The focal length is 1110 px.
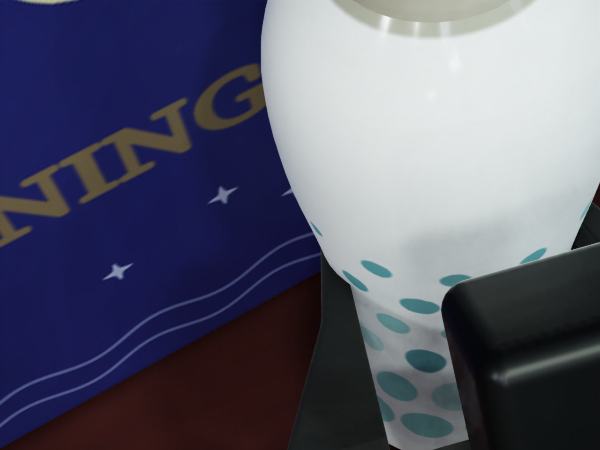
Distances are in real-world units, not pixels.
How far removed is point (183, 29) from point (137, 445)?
0.492 feet

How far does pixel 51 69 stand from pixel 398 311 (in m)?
0.092

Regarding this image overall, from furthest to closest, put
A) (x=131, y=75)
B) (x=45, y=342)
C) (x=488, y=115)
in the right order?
(x=45, y=342) > (x=131, y=75) > (x=488, y=115)

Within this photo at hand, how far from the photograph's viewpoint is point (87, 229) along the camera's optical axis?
0.934 feet

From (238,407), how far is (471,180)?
17.4 centimetres

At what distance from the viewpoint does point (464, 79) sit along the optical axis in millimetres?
182

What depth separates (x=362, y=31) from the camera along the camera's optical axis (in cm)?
18.4

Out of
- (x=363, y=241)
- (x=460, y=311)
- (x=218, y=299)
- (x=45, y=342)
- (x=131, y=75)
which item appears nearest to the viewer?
(x=460, y=311)

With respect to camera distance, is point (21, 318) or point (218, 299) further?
point (218, 299)

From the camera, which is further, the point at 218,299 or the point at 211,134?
the point at 218,299

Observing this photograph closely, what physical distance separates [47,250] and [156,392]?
0.281ft

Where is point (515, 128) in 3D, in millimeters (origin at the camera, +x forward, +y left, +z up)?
(187, -36, 16)

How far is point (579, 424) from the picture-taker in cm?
13.0

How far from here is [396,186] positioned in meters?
0.196

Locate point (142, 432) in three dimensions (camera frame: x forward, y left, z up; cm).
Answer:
(34.6, 4.9, -6.5)

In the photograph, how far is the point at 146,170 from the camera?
0.914 ft

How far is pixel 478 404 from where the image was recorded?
0.132 m

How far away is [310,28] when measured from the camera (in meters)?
0.191

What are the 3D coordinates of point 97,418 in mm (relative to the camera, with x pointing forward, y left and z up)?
(350, 64, -61)

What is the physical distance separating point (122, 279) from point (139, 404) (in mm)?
58

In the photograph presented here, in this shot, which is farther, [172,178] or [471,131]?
[172,178]

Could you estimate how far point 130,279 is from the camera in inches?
12.28

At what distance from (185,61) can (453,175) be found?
8.8cm
